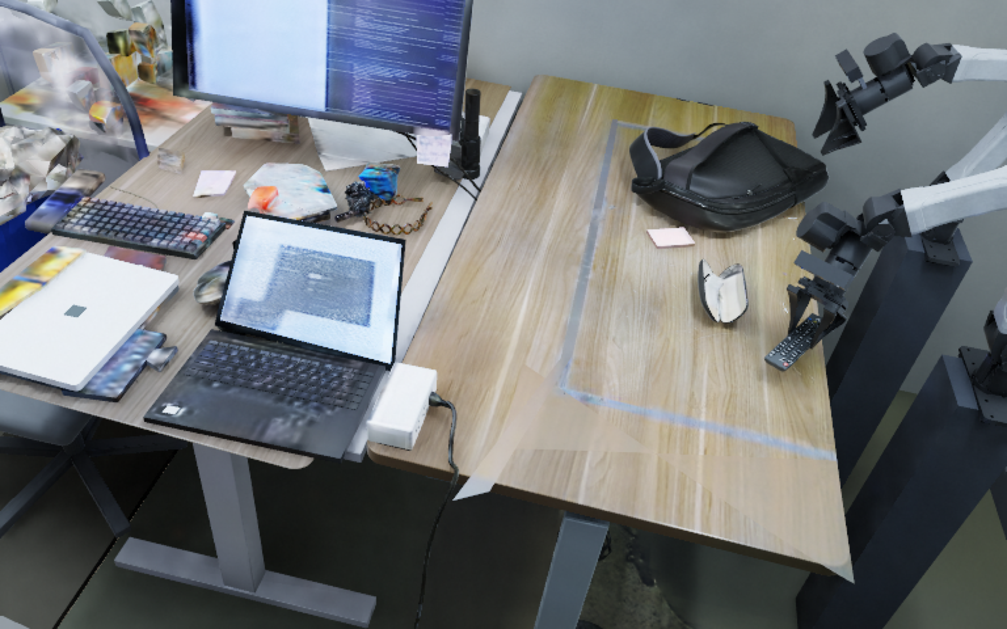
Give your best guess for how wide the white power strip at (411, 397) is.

8cm

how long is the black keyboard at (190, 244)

31cm

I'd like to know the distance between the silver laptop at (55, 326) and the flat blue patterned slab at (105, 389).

17cm

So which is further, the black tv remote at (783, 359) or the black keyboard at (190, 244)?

The black keyboard

